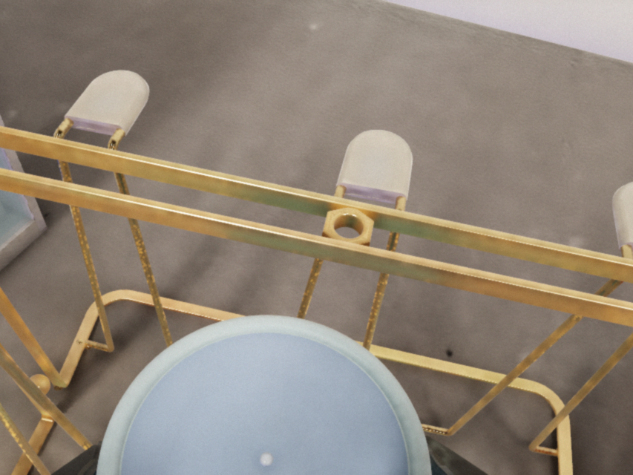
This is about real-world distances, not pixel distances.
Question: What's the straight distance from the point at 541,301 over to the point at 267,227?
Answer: They're about 5.5 cm apart.

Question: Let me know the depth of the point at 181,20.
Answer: It's roughly 44.9 cm from the lens.

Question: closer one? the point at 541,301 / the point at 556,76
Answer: the point at 541,301

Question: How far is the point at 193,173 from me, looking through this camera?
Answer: It's 13.1 cm away.

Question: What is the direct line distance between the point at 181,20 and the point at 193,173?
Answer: 35.7 cm

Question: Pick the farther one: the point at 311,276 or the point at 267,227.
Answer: It would be the point at 311,276.

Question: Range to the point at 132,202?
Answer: The depth is 12.4 cm.

